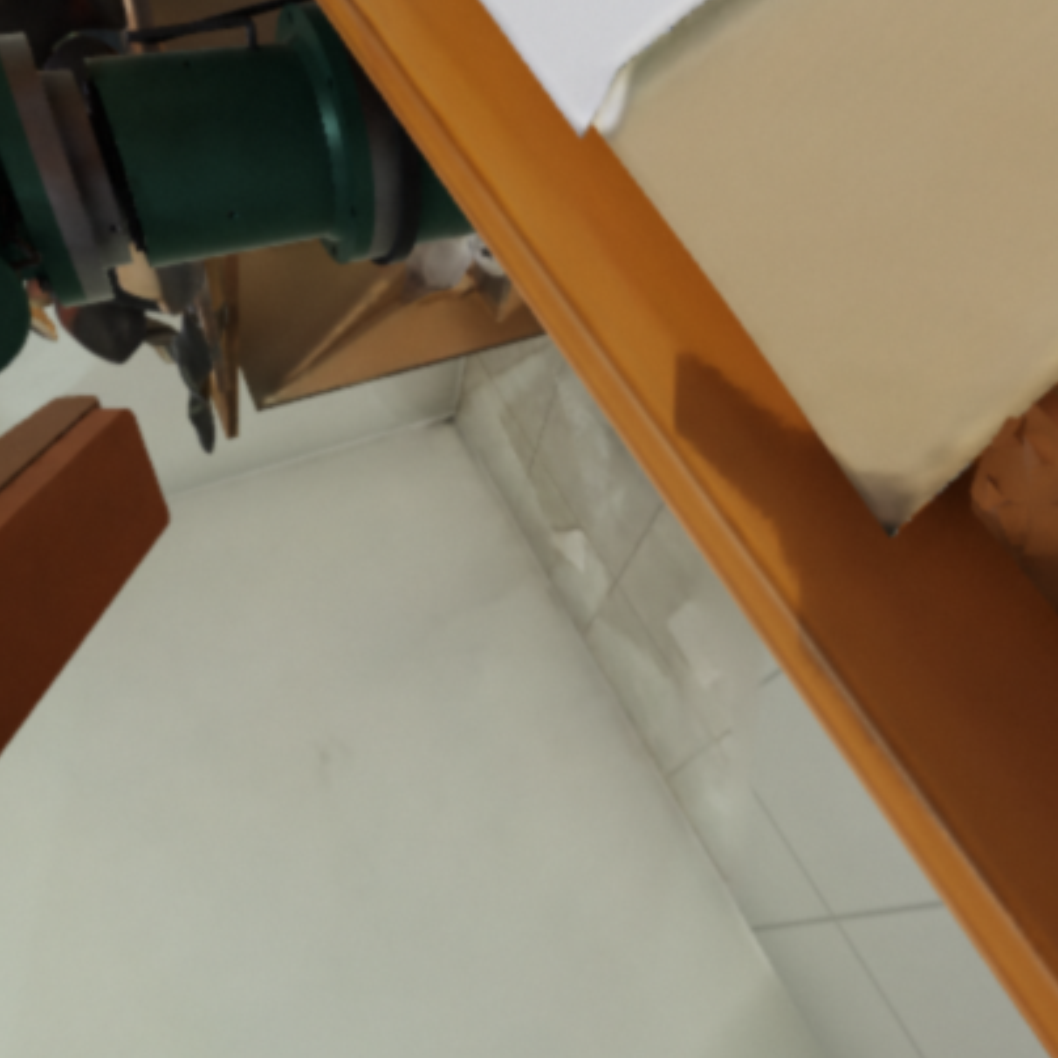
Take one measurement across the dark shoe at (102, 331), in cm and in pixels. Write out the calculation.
Physical size ≈ 11.8 cm
Edge pixels: (63, 327), (146, 336)
Size in the image = √((146 − 63)² + (336 − 327)²) = 83 px
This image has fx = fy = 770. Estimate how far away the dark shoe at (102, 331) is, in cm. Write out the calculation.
Depth = focal length × physical size / size in the image = 770 × 11.8 / 83 = 109.5 cm
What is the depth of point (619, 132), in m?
0.097
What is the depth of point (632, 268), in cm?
12.7
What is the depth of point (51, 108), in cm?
34.6
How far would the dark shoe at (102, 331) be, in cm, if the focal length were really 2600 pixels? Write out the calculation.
Depth = focal length × physical size / size in the image = 2600 × 11.8 / 83 = 369.6 cm
